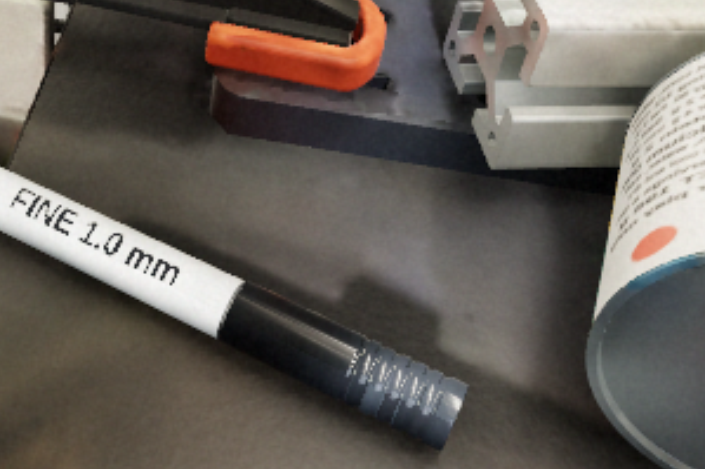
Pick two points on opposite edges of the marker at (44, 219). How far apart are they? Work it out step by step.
Actual size ≈ 1.2 cm
Endpoints: (31, 247), (57, 193)
Size in the image = √((57 − 31)² + (247 − 193)²) = 60 px
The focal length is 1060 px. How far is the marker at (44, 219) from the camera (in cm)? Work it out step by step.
Distance from the camera = focal length × actual size ÷ size in the image = 1060 × 1.2 ÷ 60 = 21.2 cm
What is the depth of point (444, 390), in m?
0.18
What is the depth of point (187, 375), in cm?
19.6
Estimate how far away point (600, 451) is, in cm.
19.3
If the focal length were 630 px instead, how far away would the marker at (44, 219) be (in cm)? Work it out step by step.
Distance from the camera = focal length × actual size ÷ size in the image = 630 × 1.2 ÷ 60 = 12.6 cm
